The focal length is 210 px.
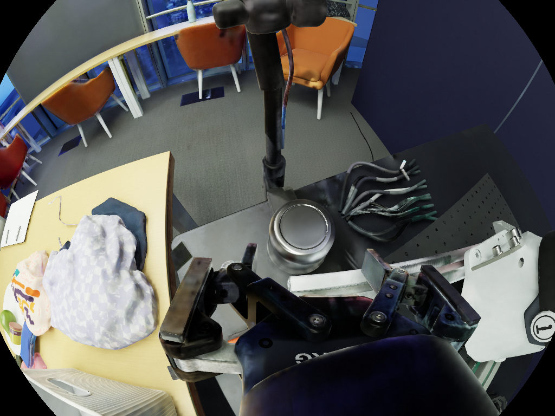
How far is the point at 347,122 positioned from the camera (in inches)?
63.25

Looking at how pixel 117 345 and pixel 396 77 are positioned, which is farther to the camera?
pixel 396 77

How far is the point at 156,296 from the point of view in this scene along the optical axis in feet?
0.976

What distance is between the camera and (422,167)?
0.319 meters

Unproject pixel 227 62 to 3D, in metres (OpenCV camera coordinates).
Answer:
(-0.431, -1.256, 1.460)

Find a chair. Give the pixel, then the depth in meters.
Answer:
[76, 86], 0.875 meters

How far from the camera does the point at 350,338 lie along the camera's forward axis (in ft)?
0.216

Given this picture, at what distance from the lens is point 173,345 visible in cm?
5.4

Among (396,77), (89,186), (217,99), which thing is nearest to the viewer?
(89,186)

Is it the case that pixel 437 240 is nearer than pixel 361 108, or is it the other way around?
pixel 437 240

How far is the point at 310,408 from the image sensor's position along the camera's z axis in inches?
1.03

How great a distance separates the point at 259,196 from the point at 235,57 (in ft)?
4.110

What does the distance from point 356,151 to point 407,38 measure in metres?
0.937

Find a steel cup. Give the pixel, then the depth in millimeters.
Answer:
[301,229], 200 millimeters

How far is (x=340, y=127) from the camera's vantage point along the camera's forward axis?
156.9 cm

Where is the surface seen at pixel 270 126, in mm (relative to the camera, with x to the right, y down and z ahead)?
(-8, -86, 210)

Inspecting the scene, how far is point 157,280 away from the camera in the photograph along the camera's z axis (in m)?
0.311

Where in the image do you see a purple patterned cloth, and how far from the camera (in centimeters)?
(85,286), 20.8 centimeters

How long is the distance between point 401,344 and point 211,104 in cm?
202.0

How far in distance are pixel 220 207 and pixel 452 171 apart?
113.0cm
